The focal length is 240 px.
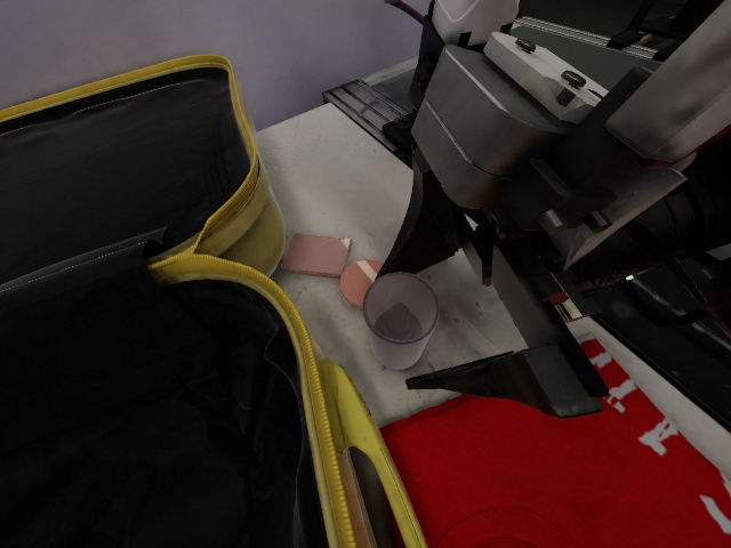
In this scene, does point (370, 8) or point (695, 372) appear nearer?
point (695, 372)

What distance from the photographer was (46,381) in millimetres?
165

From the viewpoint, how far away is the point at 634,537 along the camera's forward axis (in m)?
0.152

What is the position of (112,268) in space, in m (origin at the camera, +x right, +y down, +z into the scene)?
(-0.150, -0.003, 0.143)

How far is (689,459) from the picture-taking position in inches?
6.64

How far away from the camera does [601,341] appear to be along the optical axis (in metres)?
0.223

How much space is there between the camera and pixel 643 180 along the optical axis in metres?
0.062

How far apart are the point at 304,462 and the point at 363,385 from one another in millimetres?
115

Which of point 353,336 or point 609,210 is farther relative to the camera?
point 353,336

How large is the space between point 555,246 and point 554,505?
0.187m

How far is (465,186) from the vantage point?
6.5cm

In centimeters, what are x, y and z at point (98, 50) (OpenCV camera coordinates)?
(-37.0, -30.9, 33.6)

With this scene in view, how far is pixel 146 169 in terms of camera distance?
9.50 inches

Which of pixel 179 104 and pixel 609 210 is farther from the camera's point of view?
pixel 179 104

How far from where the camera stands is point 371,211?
1.081 feet

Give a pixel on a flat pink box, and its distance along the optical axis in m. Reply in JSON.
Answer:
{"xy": [299, 255], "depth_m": 0.288}

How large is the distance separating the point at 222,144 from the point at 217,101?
0.111m

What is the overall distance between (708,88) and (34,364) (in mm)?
298
